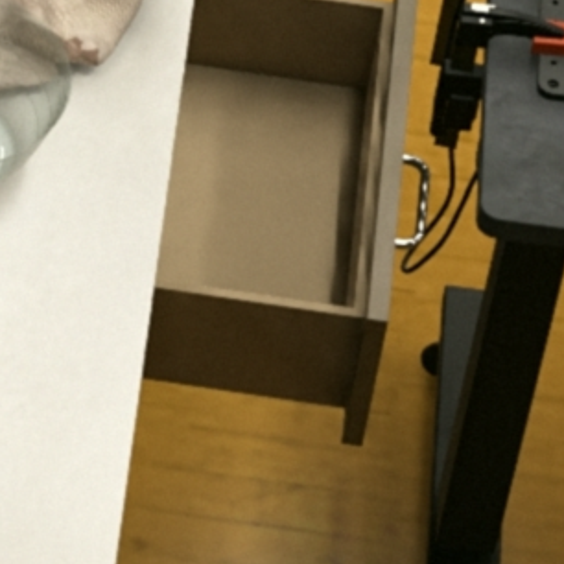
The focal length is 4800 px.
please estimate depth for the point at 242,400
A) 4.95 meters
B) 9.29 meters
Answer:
A
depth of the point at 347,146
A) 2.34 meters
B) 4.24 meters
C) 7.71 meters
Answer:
B
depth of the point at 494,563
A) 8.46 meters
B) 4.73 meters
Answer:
B
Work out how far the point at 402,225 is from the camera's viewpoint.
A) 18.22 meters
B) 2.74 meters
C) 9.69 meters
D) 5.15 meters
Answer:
D
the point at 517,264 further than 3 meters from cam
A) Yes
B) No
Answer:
A
